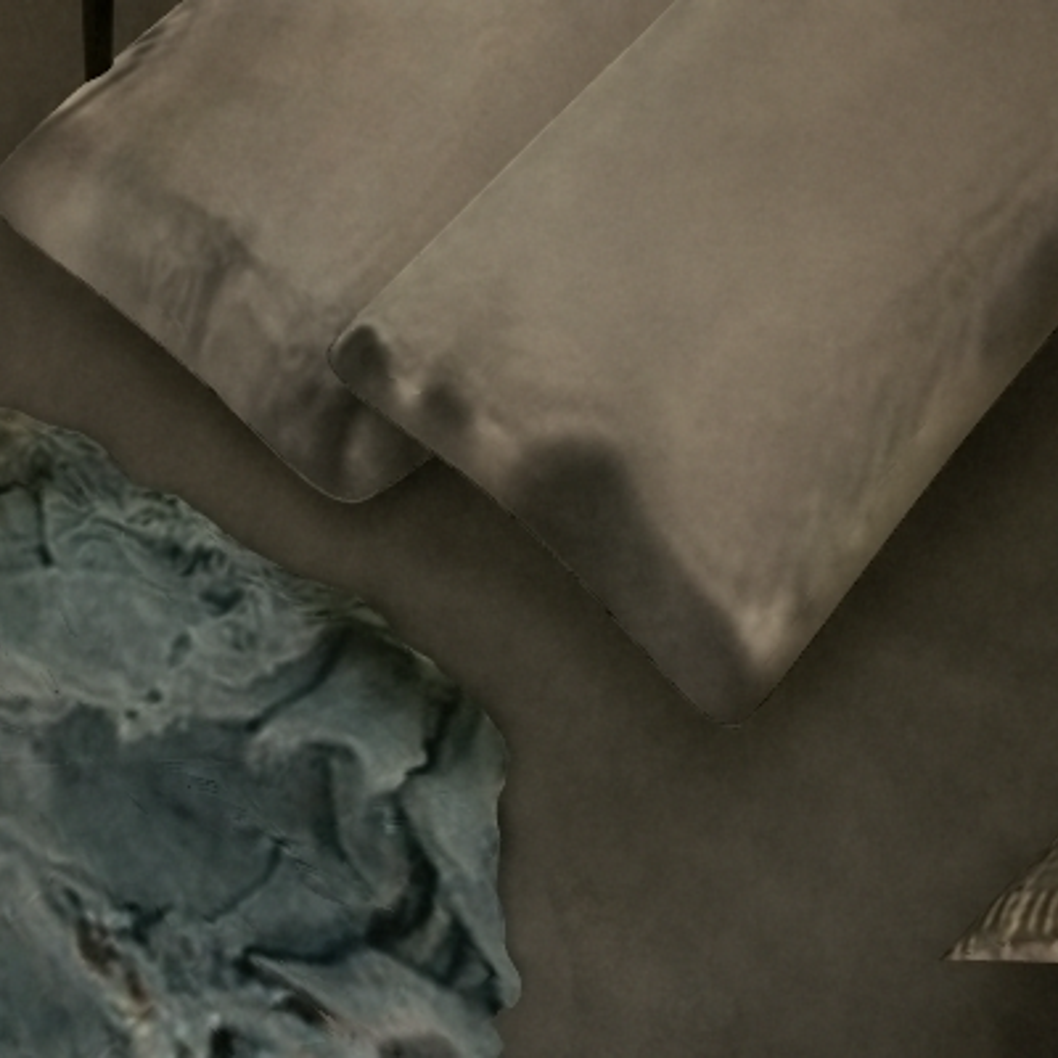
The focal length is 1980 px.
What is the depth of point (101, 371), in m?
1.483
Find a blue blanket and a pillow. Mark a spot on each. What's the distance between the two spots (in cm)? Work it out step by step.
Blue blanket: pixel (289, 818), depth ≈ 133.5 cm
Pillow: pixel (755, 398), depth ≈ 121.9 cm
Gap in the image plane ≈ 40.2 cm
Depth gap = 133.5 − 121.9 = 11.6 cm
Straight-line distance = √(gap in the image plane² + depth gap²) = √(40.2² + 11.6²) = 41.8 cm
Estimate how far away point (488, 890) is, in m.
1.310
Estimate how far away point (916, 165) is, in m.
1.236
